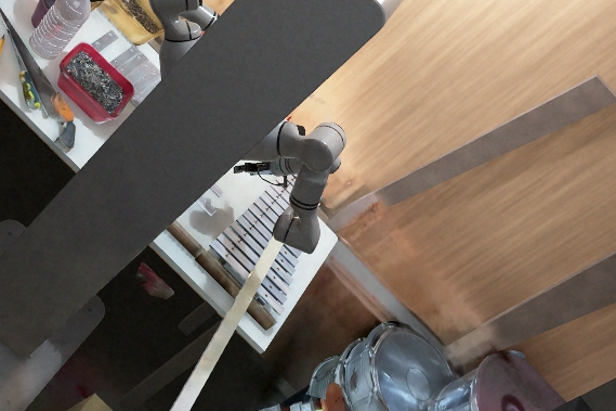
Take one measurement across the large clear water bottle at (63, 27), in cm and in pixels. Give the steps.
True size ~ 8.8 cm
Opposite edges: (46, 14), (74, 35)
Size in the image = sqrt((74 - 46)**2 + (35 - 14)**2) = 35 px
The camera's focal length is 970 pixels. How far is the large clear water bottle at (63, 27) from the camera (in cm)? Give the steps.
Distance = focal length * true size / size in the image = 970 * 8.8 / 35 = 243.9 cm
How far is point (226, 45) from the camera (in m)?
1.828
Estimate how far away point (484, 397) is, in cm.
281.2
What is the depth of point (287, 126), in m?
2.164
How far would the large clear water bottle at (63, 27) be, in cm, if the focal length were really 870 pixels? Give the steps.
Distance = focal length * true size / size in the image = 870 * 8.8 / 35 = 218.7 cm
